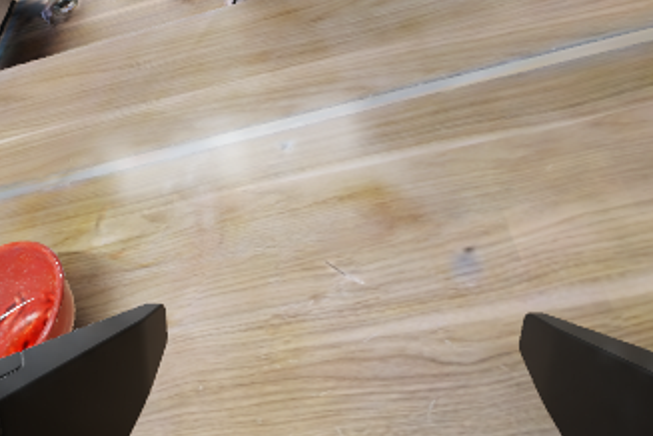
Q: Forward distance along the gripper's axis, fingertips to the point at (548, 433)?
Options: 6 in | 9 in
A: 6 in
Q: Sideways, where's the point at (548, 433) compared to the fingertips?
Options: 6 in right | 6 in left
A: 6 in right
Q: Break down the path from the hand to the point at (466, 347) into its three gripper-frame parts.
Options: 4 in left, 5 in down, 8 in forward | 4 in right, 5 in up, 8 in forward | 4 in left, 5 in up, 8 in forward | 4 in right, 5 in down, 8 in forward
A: 4 in right, 5 in down, 8 in forward
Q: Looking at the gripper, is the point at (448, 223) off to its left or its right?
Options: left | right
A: right
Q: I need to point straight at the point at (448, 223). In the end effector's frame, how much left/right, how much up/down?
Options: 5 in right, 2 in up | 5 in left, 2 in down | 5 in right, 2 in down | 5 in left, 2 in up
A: 5 in right, 2 in down
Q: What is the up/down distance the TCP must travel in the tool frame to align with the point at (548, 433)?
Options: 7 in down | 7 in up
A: 7 in down
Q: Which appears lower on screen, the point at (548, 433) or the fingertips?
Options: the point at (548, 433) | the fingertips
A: the point at (548, 433)
